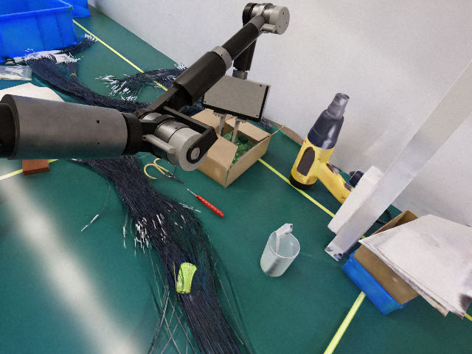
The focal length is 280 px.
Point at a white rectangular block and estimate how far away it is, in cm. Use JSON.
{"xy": [366, 181], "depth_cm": 54.7}
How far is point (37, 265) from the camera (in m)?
0.517
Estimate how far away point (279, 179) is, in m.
0.807
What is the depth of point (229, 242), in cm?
62.7
